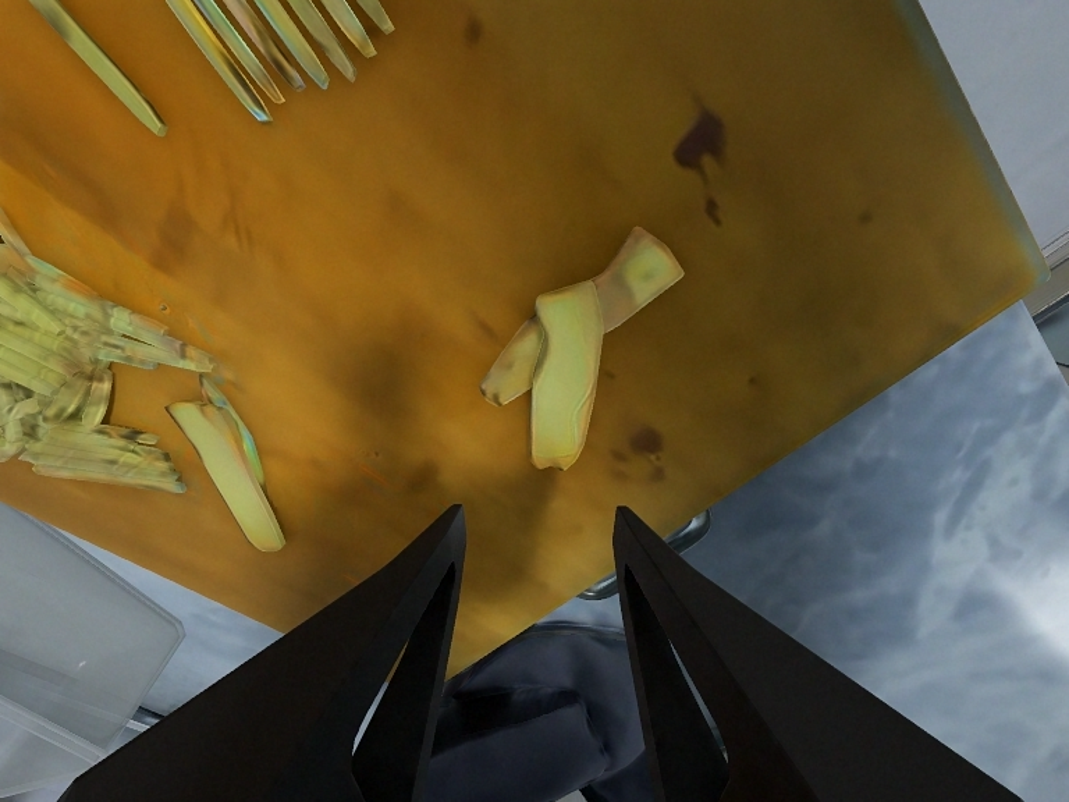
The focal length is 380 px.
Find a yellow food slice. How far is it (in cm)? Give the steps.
Position in the image: (574, 351)
Edges: (533, 373), (596, 376)
Span in the image = sqrt((596 - 533)**2 + (376 - 373)**2) = 63 px
Actual span ~ 2.3 cm
Distance from the camera = focal length * actual span / span in the image = 380 * 2.3 / 63 = 13.9 cm
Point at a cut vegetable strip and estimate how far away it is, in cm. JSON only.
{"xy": [308, 61], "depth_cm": 9.9}
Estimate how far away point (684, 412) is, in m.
0.146
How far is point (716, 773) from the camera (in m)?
0.071
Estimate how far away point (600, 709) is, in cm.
20.9
